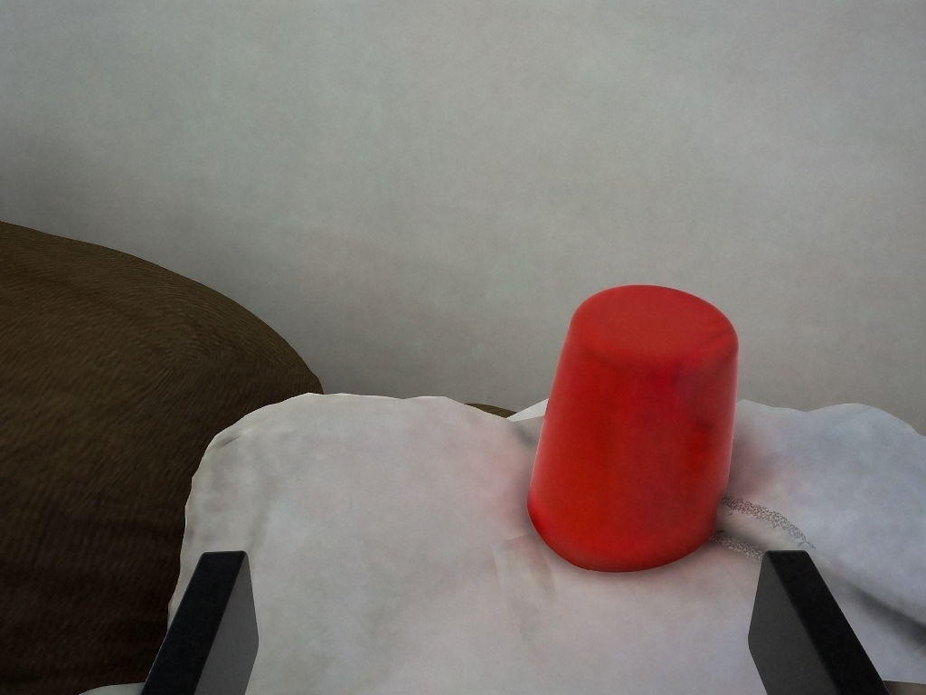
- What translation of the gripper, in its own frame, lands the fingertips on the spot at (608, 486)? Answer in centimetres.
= right 4.1, down 6.1, forward 10.9
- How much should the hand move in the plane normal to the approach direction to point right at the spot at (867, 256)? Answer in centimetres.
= right 21.1, down 4.9
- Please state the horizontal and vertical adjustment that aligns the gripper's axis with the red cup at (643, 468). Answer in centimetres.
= right 5.1, down 5.2
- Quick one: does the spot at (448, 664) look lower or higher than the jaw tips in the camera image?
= lower
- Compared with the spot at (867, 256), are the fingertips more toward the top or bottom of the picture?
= bottom
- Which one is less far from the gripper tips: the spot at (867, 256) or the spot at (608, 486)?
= spot at (608, 486)
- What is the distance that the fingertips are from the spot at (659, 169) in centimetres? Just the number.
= 39.0
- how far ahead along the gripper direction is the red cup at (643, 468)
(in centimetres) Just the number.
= 10.6
